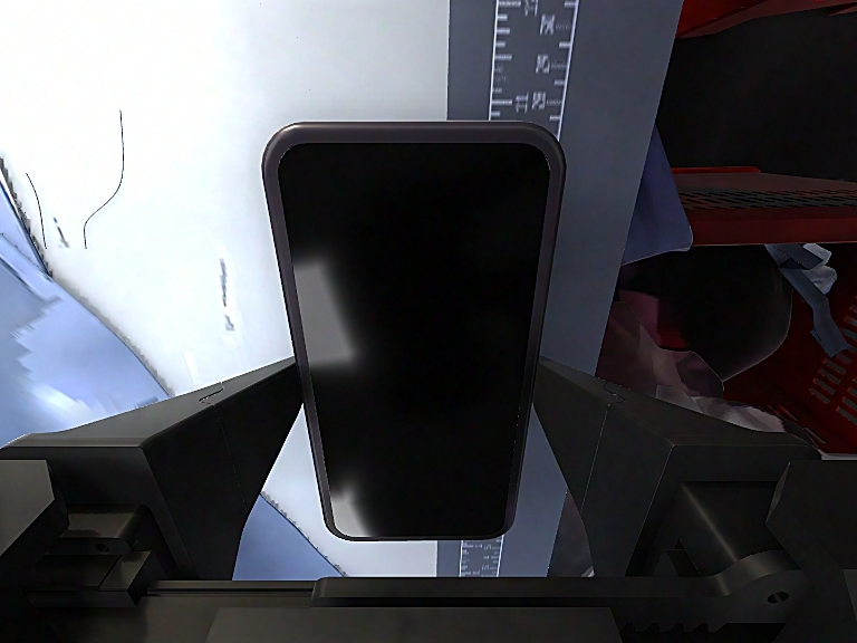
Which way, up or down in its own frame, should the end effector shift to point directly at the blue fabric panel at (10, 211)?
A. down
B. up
B
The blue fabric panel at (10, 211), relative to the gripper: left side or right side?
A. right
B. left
B
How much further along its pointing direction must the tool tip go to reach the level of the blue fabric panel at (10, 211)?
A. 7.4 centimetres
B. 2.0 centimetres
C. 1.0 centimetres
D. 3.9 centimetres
B
